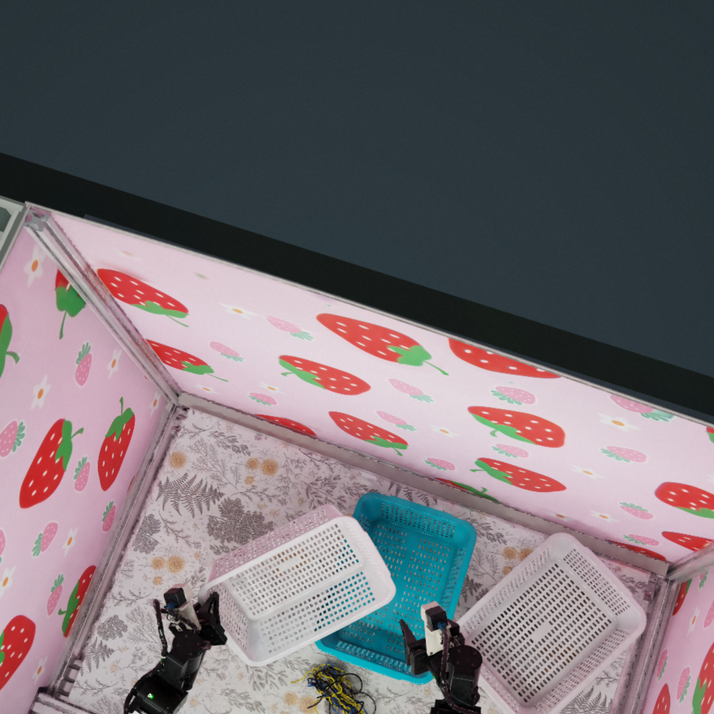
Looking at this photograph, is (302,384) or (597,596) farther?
(597,596)

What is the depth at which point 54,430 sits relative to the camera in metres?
1.962

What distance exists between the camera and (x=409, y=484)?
2.430m

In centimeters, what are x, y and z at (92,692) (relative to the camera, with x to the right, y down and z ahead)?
(-58.0, 73.7, 231.4)

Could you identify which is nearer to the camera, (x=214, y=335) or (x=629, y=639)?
(x=214, y=335)

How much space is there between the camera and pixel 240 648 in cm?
215.3

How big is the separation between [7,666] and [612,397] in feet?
4.386

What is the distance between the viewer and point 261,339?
1.897 m

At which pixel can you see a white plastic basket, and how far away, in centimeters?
(256,644), 221.2 centimeters

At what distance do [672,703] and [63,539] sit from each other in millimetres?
1237

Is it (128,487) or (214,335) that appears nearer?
(214,335)

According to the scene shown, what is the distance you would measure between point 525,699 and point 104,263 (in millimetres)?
1271

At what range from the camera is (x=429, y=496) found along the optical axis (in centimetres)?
240.5

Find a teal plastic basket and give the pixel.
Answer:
[463, 535]

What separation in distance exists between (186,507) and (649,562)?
103.5cm

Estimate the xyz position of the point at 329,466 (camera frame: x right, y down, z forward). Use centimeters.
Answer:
(-6.4, 24.9, 243.9)

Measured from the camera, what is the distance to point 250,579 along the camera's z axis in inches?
86.56

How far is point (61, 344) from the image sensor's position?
187.6 cm

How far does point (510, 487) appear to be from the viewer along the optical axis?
2255 millimetres
